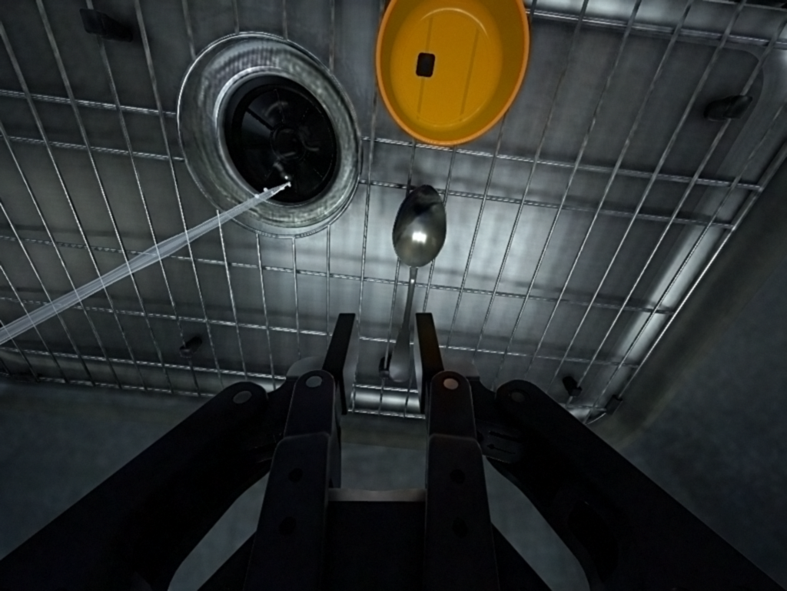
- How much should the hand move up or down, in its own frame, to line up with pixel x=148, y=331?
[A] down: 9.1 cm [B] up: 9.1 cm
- A
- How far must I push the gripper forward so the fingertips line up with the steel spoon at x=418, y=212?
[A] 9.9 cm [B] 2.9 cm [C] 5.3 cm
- A
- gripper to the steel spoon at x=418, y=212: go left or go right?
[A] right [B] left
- A
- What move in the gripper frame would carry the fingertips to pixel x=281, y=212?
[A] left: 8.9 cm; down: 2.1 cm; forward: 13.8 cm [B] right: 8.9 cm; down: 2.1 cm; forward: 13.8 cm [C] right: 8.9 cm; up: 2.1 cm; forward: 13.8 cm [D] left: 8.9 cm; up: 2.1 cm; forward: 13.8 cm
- D
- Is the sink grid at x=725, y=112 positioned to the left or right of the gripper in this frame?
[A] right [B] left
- A
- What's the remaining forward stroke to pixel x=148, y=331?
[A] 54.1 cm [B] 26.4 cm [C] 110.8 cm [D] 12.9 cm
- D
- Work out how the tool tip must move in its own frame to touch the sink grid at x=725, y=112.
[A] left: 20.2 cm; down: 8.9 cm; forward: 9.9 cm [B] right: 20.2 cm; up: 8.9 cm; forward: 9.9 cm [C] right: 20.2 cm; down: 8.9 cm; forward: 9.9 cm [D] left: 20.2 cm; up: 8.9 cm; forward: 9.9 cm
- B
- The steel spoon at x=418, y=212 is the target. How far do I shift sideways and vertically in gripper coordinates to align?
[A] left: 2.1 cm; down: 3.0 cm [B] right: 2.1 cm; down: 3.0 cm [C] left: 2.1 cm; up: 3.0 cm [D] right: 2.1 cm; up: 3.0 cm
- D
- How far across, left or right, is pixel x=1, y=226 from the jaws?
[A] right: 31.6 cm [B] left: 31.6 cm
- B
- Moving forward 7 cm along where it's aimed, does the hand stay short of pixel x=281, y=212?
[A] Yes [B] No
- A
